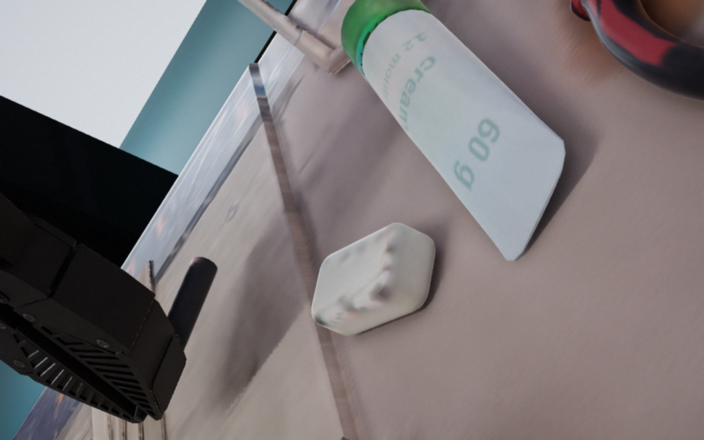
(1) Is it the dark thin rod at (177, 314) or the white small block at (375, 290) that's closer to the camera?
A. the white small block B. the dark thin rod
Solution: A.
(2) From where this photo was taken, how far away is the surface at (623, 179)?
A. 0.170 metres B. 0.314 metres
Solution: B.
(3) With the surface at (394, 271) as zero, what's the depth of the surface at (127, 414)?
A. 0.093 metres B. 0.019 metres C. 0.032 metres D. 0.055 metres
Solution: A.
